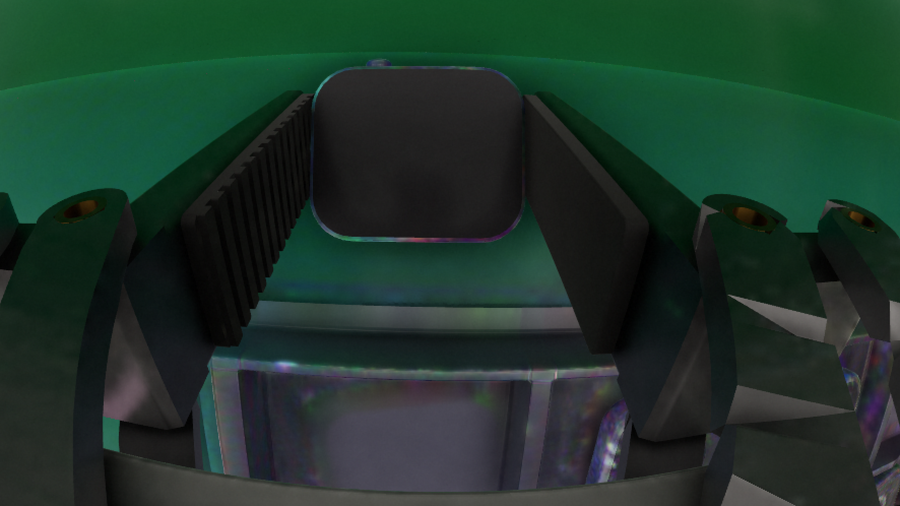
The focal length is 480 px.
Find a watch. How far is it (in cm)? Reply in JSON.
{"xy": [425, 176], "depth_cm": 10.2}
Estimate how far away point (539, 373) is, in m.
0.105
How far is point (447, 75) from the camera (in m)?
0.100
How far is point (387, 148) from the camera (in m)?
0.102
